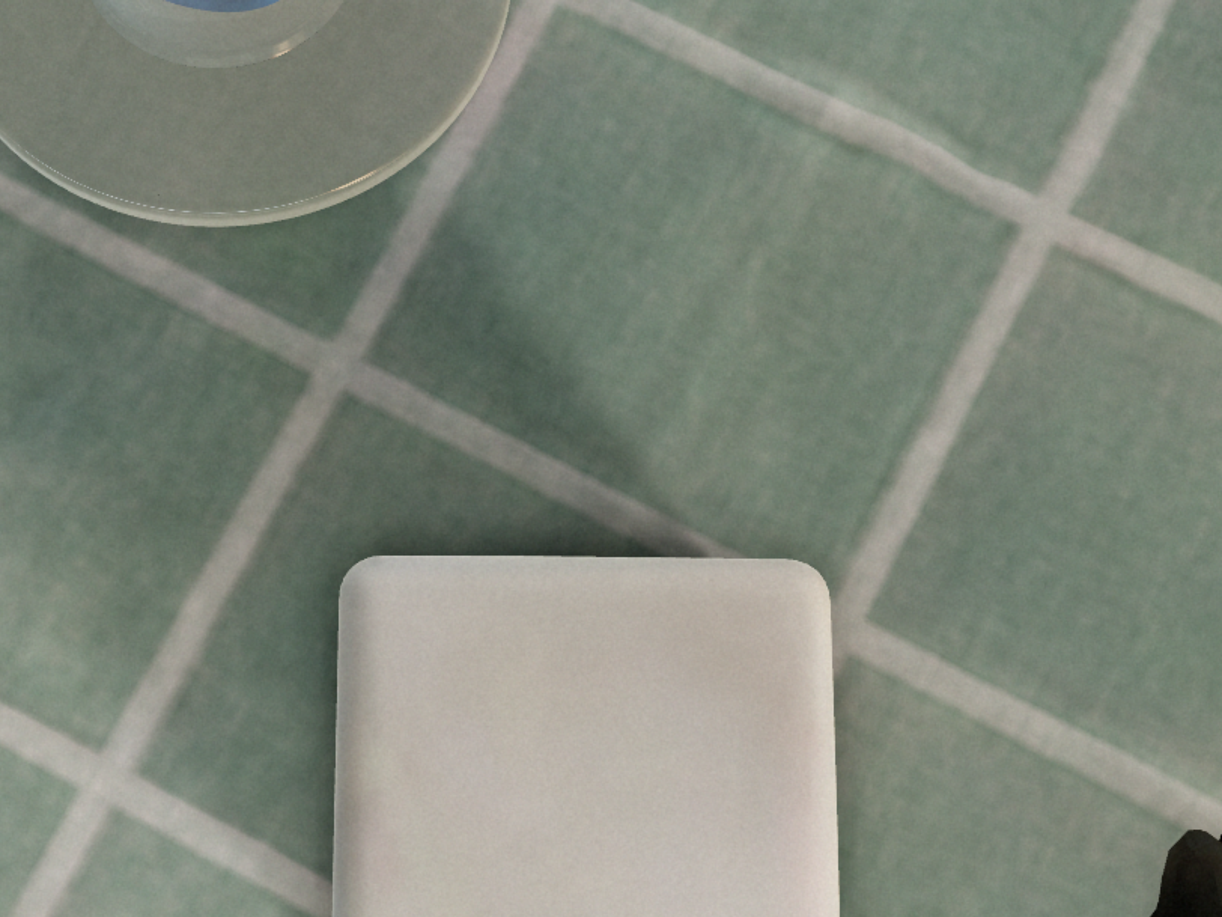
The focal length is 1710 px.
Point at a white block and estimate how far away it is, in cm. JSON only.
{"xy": [497, 750], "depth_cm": 11.0}
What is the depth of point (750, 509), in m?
0.141
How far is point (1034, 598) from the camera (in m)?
0.140
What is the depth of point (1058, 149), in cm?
14.5
